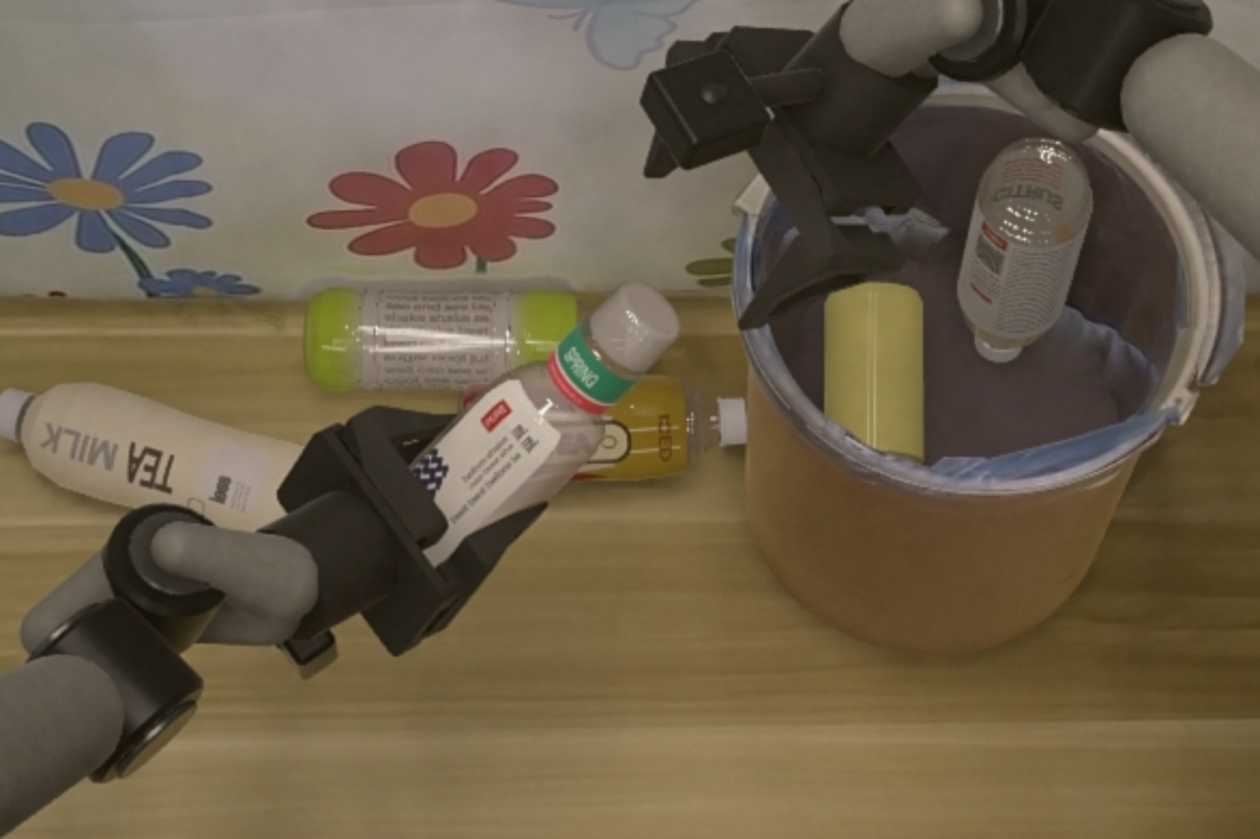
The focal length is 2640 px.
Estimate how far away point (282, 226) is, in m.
1.599
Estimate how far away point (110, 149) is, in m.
1.505
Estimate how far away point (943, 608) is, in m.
1.513
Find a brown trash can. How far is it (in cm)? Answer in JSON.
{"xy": [894, 554], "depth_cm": 145.3}
